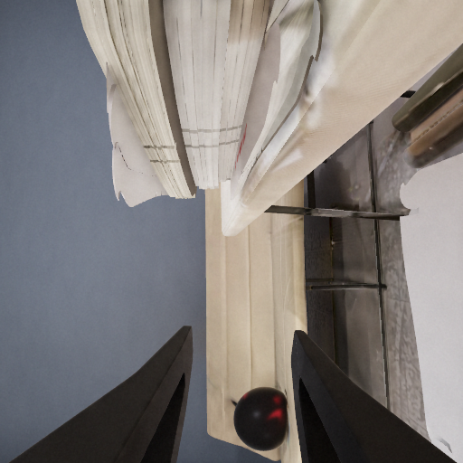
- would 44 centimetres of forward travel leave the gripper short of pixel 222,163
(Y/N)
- N
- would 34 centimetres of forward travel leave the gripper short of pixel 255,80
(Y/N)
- N
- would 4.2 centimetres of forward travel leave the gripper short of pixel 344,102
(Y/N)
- Y
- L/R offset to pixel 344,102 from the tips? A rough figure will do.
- 5 centimetres to the right
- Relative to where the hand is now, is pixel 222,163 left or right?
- left
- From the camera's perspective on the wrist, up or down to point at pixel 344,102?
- up
